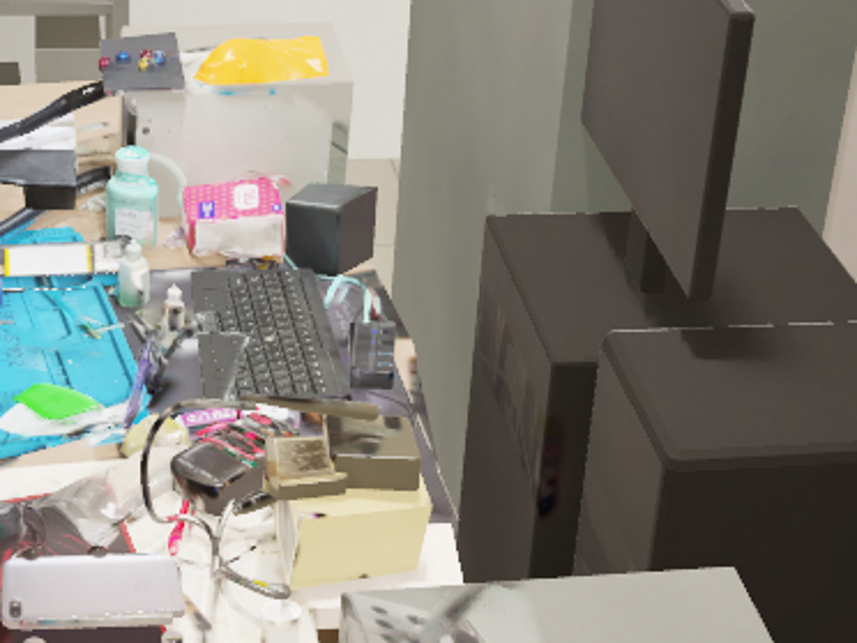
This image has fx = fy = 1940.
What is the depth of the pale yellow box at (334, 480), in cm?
174.0
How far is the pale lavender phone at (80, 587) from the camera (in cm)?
160.4
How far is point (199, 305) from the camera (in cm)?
212.1
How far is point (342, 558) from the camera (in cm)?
170.6
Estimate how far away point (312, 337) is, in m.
2.07
